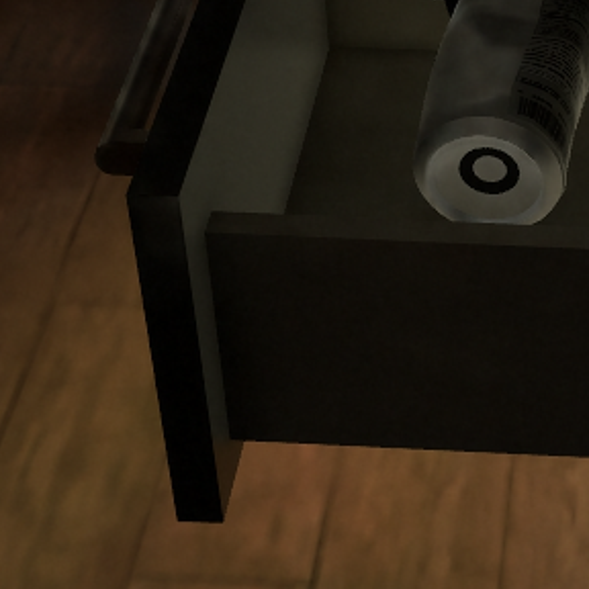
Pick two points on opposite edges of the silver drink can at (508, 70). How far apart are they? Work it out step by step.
Real span ≈ 6.1 cm
Endpoints: (437, 52), (588, 91)
Apparent span = √((588 - 437)² + (91 - 52)²) = 156 px
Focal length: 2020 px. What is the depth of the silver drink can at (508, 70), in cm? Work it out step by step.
Depth = focal length × real span / apparent span = 2020 × 6.1 / 156 = 79.0 cm
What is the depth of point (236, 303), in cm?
72.6
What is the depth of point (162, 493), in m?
1.544
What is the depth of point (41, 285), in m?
1.742
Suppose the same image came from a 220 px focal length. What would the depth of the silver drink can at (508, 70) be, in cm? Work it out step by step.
Depth = focal length × real span / apparent span = 220 × 6.1 / 156 = 8.6 cm
